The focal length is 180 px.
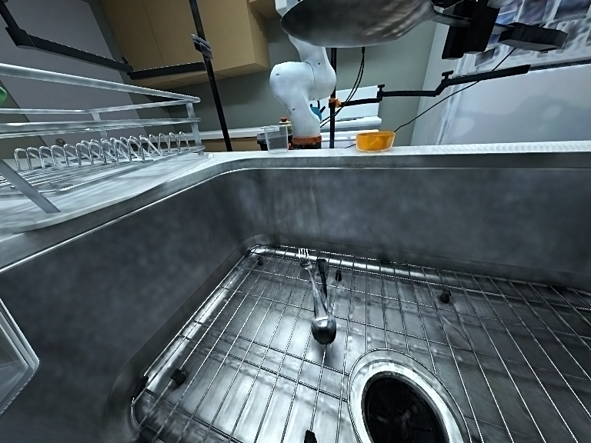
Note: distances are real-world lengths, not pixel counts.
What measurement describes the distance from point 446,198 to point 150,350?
0.539 meters

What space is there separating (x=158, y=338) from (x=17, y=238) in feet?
0.675

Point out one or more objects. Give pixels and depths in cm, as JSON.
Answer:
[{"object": "steel fork", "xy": [323, 314], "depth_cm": 28.8}, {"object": "orange bowl", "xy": [385, 141], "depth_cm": 34.8}, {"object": "steel spoon", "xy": [322, 333], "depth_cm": 27.3}, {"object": "clear container", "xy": [275, 134], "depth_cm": 40.6}, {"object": "sink grid", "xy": [148, 434], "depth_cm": 19.9}, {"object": "metal dish rack", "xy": [21, 183], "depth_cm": 17.3}]

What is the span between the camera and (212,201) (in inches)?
14.82

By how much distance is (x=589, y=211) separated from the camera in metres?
0.271

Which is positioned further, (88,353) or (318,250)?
(318,250)

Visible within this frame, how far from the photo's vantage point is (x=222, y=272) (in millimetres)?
399

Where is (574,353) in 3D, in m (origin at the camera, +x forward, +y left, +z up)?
(0.247, -0.379, -0.179)

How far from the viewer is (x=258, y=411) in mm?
225

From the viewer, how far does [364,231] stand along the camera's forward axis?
1.304 ft

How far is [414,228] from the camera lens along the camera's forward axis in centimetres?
36.1

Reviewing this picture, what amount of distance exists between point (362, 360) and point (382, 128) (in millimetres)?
2015

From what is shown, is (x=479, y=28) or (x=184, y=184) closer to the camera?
(x=479, y=28)

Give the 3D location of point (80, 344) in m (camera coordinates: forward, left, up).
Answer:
(0.201, 0.239, -0.137)

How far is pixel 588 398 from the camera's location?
0.211 m

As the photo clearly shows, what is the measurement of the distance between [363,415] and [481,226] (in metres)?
0.352

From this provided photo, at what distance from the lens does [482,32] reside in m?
0.153

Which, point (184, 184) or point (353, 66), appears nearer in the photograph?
point (184, 184)
